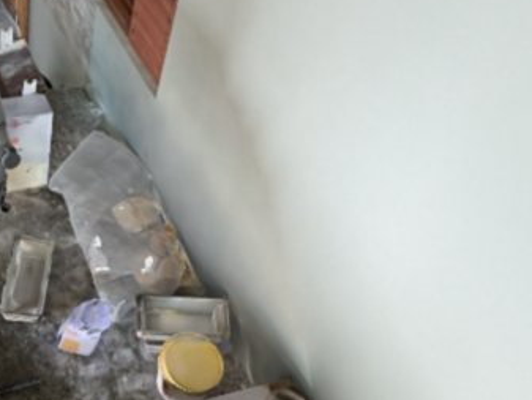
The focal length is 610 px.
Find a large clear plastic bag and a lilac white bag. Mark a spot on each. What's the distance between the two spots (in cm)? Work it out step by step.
Large clear plastic bag: at (128, 249), depth ≈ 209.5 cm
Lilac white bag: at (73, 337), depth ≈ 184.4 cm
Gap across the image ≈ 26.9 cm
Depth gap = 209.5 − 184.4 = 25.1 cm
Straight-line distance = √(gap across the image² + depth gap²) = √(26.9² + 25.1²) = 36.8 cm
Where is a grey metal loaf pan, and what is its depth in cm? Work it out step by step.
Position in the image: (30, 286)
Edges: (6, 274), (47, 282)
Span in the image = √((47 − 6)² + (282 − 274)²) = 42 px
True span ≈ 13.3 cm
Distance = focal length × true span ÷ span in the image = 610 × 13.3 ÷ 42 = 193.2 cm
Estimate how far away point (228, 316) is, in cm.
194.5
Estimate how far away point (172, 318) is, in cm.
198.5
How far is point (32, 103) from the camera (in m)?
2.069
